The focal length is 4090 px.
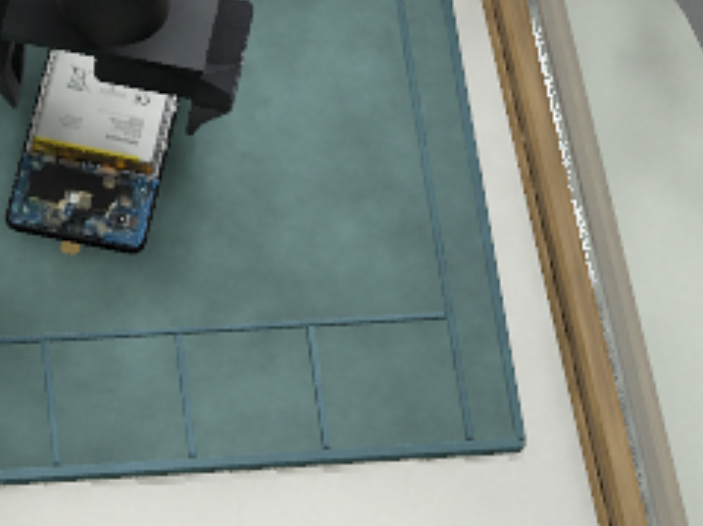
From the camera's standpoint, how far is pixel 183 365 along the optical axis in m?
2.063

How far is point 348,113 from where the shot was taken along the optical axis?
215.6 cm

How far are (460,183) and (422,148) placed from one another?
0.092 feet

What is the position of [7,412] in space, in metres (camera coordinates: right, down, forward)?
(-0.171, 0.075, 2.041)

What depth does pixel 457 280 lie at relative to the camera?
6.917ft

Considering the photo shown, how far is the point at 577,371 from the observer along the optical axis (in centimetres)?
208.3

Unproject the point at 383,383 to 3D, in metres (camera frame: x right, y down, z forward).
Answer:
(0.016, 0.061, 2.072)

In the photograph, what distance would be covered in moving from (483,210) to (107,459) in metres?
0.248

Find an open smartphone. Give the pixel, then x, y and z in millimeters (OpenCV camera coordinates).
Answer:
(48, 198), at (-155, -33, 2100)

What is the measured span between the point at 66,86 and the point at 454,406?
0.881 ft

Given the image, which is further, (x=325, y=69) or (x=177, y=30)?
(x=325, y=69)

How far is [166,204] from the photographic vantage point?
211.5 cm

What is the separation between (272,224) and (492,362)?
0.449ft

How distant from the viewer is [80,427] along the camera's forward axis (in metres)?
2.040

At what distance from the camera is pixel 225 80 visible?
204.6cm

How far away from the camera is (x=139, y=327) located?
81.66 inches
